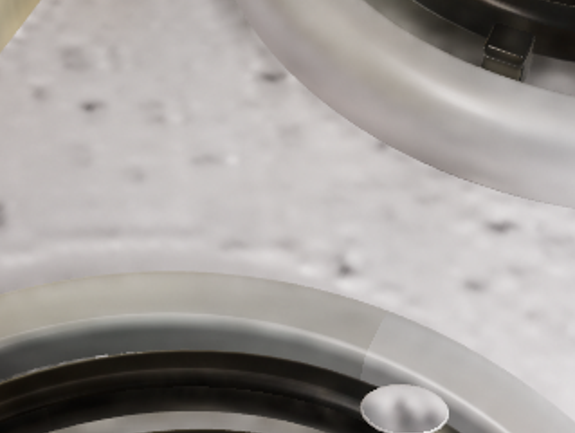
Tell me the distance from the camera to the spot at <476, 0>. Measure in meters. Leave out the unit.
0.196
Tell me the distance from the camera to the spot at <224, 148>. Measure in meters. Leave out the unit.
0.202
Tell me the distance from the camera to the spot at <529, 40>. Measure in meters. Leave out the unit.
0.194
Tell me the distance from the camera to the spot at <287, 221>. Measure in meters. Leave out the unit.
0.194
